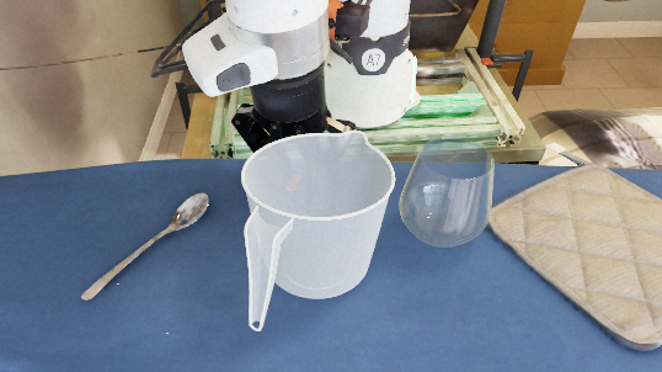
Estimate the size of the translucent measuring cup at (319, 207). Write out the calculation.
Actual span ≈ 16.1 cm
Opposite edges: (315, 133), (324, 297)
Span in the image = √((324 - 315)² + (297 - 133)²) = 164 px
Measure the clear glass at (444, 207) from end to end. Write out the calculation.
Actual span ≈ 11.4 cm
Opposite edges: (435, 246), (462, 137)
Span in the image = √((462 - 435)² + (246 - 137)²) = 112 px
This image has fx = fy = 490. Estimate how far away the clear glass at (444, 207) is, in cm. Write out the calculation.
Depth = focal length · actual span / span in the image = 490 · 11.4 / 112 = 49.9 cm
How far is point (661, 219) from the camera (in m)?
0.54
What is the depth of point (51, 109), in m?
1.31
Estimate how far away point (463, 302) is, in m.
0.47
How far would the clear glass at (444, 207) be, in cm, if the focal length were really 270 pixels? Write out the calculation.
Depth = focal length · actual span / span in the image = 270 · 11.4 / 112 = 27.5 cm
